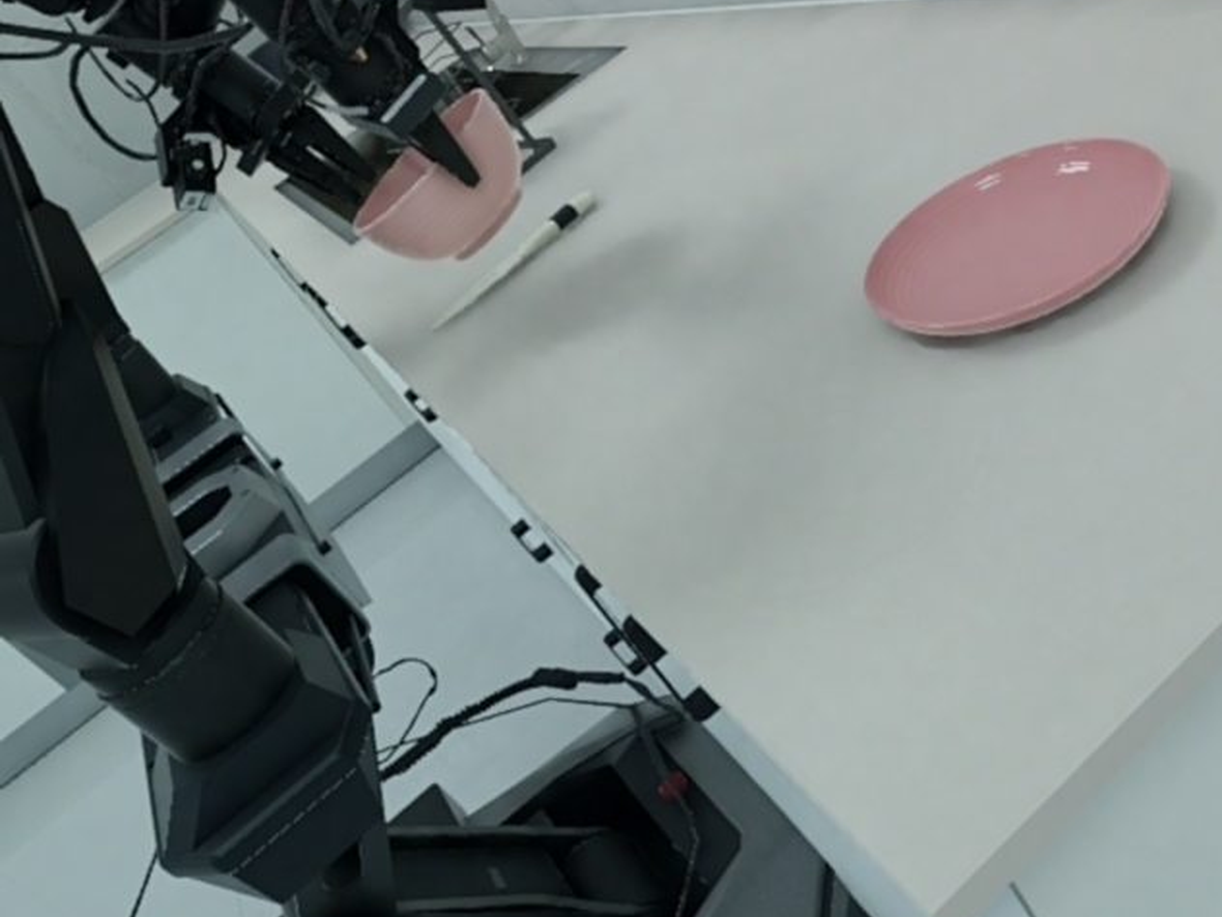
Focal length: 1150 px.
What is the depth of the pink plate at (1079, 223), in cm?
61.2
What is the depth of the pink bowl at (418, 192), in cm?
87.2
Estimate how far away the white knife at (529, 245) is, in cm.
107.4
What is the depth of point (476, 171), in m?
0.83
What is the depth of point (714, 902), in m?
1.11
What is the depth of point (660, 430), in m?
0.70
